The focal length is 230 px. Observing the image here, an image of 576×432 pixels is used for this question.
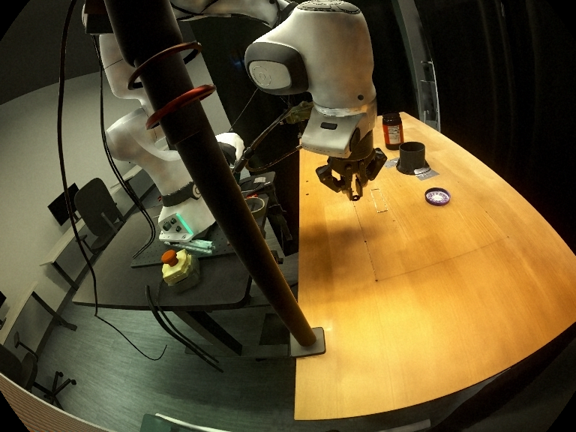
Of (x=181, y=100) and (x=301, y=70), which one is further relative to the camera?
(x=301, y=70)

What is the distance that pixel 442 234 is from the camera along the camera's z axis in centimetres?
39.6

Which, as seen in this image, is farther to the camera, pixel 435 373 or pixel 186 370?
pixel 186 370

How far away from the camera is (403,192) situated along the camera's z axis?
0.54 m

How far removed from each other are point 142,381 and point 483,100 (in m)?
2.51

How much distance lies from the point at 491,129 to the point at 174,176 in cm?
118.4

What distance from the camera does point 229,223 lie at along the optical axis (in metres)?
0.17

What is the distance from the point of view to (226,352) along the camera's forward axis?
3.454ft

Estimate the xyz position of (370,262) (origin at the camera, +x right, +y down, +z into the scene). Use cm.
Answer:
(15.4, 8.8, 41.1)

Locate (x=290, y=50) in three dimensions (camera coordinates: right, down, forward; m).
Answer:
(0.003, -0.191, 0.221)

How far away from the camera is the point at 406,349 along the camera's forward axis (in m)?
0.26

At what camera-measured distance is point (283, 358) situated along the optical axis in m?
1.09

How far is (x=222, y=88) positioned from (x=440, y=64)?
112.8 centimetres

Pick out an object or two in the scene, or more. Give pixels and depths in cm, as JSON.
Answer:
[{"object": "black cup", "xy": [408, 161], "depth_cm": 58.2}, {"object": "stop button", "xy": [178, 270], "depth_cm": 49.6}, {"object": "dark jar", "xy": [395, 121], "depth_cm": 66.4}]

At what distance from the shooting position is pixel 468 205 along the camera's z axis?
16.70 inches

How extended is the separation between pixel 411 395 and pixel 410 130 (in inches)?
36.66

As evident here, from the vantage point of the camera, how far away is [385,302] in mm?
337

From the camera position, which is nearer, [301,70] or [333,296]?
[301,70]
